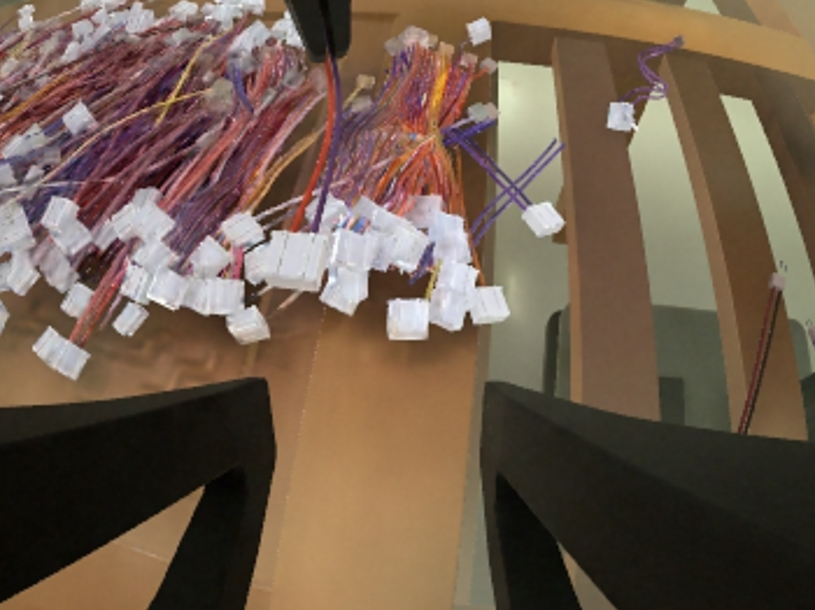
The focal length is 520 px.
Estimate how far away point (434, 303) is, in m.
0.135
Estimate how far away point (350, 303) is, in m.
0.134
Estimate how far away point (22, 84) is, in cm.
17.7
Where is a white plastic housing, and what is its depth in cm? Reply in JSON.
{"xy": [306, 273], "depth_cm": 8.3}
